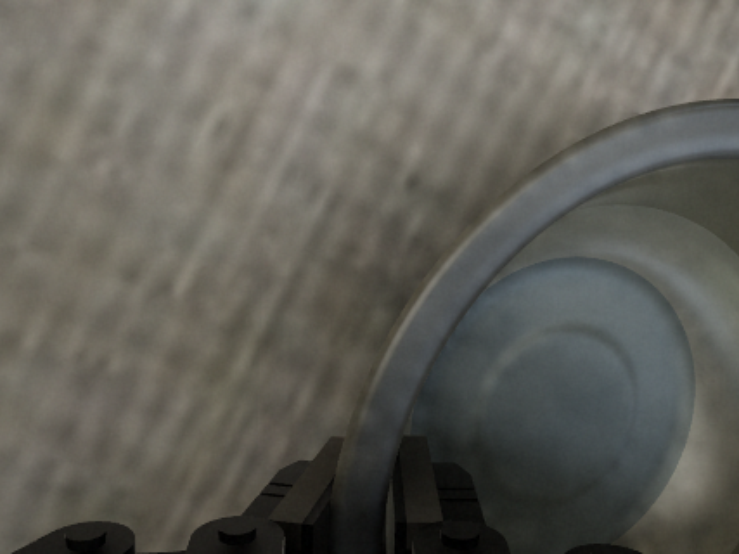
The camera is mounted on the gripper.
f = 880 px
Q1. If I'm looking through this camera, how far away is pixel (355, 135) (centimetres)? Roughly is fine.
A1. about 18 centimetres

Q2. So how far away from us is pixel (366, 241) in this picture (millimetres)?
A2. about 188 millimetres

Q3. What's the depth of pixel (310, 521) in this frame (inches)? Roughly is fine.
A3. about 5 inches

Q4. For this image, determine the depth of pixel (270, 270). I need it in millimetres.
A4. about 182 millimetres

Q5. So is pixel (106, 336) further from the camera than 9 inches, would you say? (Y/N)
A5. N

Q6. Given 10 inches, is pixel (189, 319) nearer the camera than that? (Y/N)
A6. Y

